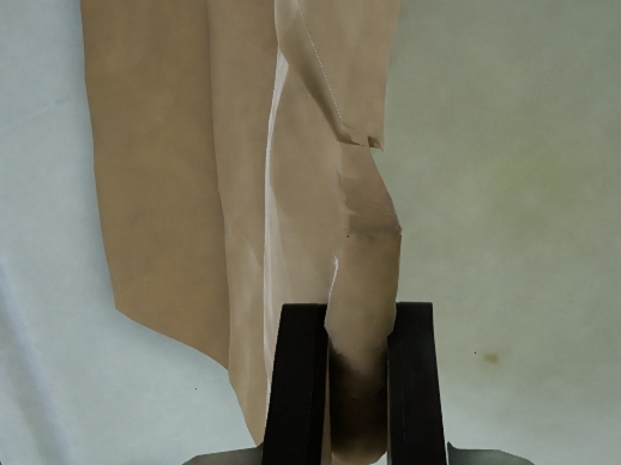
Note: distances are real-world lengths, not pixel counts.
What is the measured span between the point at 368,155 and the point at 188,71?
0.122m

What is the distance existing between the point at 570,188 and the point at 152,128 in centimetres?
11.3

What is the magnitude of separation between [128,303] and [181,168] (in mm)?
56

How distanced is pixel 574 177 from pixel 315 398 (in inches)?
7.07

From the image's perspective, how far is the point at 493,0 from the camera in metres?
0.271

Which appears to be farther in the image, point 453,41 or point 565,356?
point 565,356

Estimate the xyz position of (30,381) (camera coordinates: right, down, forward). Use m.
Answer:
(-0.086, 0.046, 0.349)

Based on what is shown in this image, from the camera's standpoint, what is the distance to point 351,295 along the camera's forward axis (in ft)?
0.473

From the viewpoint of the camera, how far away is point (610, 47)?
276mm

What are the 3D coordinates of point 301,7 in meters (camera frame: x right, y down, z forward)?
(-0.001, -0.034, 0.166)

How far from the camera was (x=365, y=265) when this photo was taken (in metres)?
0.145

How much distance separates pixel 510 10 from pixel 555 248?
0.074 metres

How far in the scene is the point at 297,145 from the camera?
0.547 ft

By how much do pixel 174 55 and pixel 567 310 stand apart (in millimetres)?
140

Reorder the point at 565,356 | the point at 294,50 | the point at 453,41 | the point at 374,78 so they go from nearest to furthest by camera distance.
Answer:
the point at 374,78 → the point at 294,50 → the point at 453,41 → the point at 565,356

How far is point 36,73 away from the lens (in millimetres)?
288

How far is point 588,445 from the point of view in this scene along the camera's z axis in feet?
1.155

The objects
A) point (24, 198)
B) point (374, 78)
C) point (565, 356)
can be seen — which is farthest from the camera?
point (565, 356)

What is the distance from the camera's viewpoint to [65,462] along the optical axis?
0.368 m

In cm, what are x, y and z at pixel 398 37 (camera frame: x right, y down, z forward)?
(2.2, -4.9, 27.8)

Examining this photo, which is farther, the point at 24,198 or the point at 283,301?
the point at 24,198

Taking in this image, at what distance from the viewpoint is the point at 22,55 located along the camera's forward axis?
11.23 inches

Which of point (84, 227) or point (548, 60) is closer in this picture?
point (548, 60)
